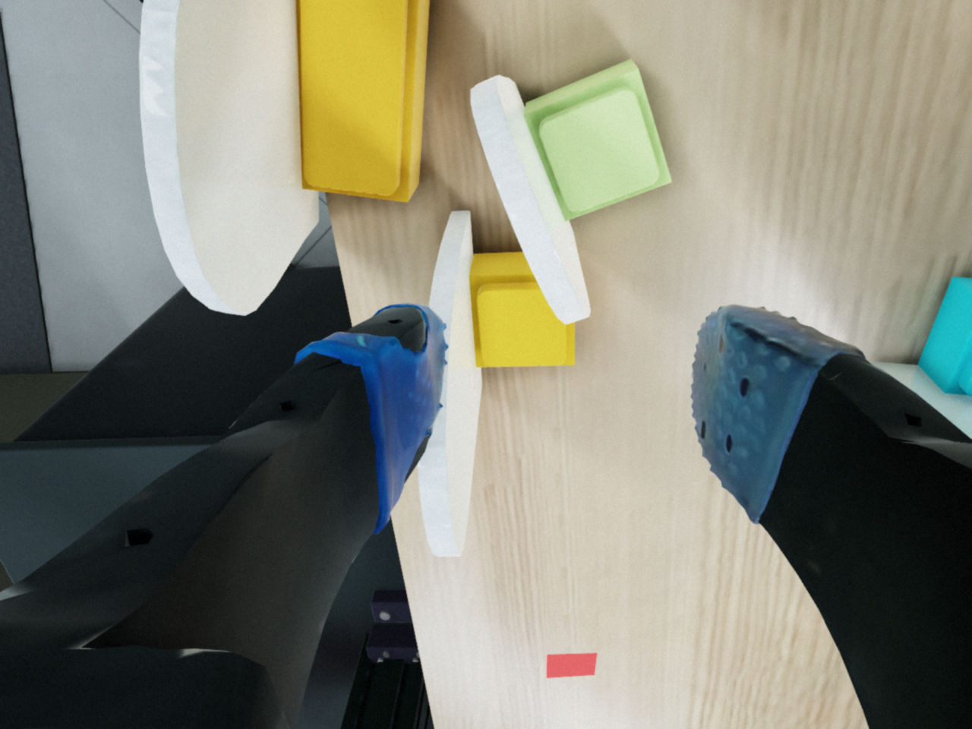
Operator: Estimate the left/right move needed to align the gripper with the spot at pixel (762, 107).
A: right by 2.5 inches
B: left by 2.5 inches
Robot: A
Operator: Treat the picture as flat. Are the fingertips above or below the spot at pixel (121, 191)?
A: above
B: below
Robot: B
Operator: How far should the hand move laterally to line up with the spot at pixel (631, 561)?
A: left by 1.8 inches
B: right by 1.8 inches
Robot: B
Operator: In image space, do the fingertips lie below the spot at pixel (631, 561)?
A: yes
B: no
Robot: B
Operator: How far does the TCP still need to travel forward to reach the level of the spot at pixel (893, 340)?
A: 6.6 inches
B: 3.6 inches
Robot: B
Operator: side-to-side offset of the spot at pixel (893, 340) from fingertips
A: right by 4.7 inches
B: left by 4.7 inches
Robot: A
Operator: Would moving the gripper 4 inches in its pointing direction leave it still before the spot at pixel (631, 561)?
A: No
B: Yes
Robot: A
